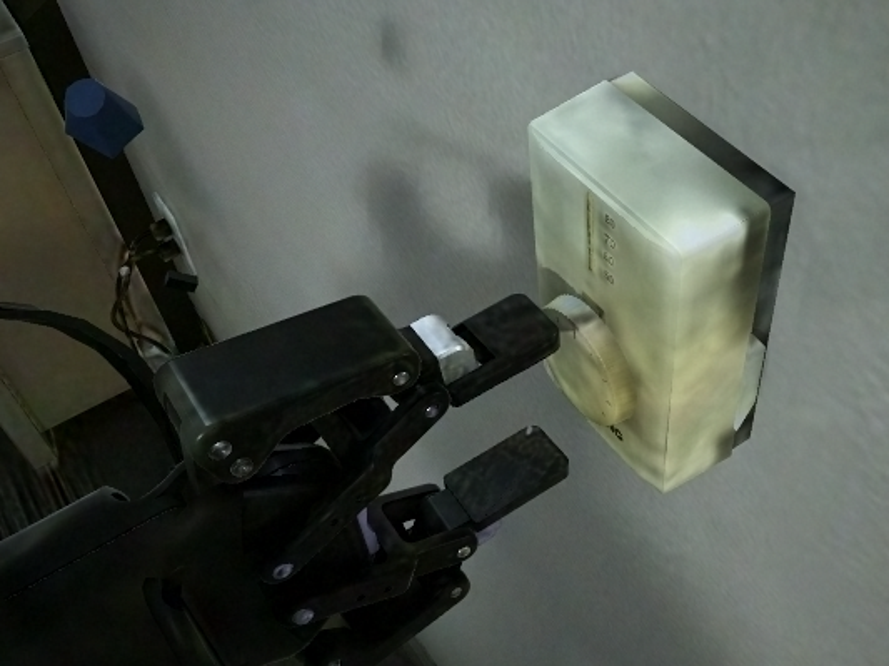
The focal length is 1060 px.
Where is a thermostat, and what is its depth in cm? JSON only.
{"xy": [711, 279], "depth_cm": 27.9}
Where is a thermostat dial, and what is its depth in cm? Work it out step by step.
Pixel: (591, 346)
Opposite edges: (555, 299), (617, 422)
Size in pixels = √((617 - 555)² + (422 - 299)²) = 138 px
Actual size ≈ 4.3 cm
Depth = focal length × actual size / size in pixels = 1060 × 4.3 / 138 = 33.0 cm
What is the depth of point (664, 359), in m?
0.298
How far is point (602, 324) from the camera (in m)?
0.318
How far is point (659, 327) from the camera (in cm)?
29.0
